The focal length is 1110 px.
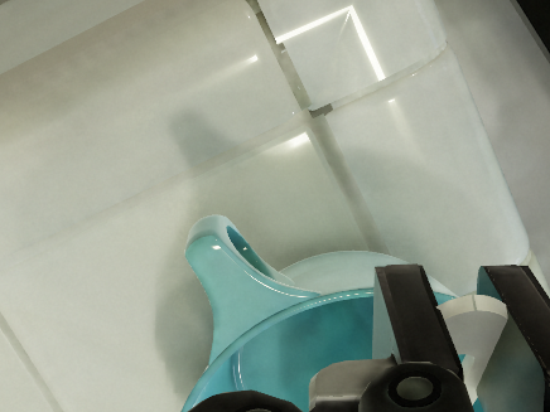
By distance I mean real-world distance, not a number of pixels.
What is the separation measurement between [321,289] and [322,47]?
0.227ft

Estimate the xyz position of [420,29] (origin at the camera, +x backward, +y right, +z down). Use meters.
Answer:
(-0.293, 0.038, -0.046)

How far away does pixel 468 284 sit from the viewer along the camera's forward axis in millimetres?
315

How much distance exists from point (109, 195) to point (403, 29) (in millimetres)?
90

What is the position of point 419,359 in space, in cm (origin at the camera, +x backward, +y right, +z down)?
(-13.8, 1.8, 1.9)

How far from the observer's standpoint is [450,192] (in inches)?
12.04

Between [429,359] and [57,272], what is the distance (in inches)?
7.46

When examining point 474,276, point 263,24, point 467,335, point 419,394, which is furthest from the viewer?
point 474,276

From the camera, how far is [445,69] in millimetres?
299

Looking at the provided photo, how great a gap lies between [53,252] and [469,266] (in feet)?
0.38

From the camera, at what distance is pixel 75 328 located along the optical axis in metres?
0.32

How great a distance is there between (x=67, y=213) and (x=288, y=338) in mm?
72

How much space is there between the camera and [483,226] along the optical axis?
31.0cm

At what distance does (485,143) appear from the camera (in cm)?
30.9

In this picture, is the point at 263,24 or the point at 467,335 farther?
the point at 263,24

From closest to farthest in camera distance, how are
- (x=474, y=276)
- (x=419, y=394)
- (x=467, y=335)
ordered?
(x=419, y=394) < (x=467, y=335) < (x=474, y=276)

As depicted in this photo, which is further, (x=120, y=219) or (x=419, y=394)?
(x=120, y=219)

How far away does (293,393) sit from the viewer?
0.32 meters

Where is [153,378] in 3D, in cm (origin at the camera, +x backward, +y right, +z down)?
(-32.1, -3.6, 5.0)

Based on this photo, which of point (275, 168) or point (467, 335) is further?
point (275, 168)

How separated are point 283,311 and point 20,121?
9.6cm

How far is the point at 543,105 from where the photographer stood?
1.27 m

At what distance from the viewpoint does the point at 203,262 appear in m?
0.24
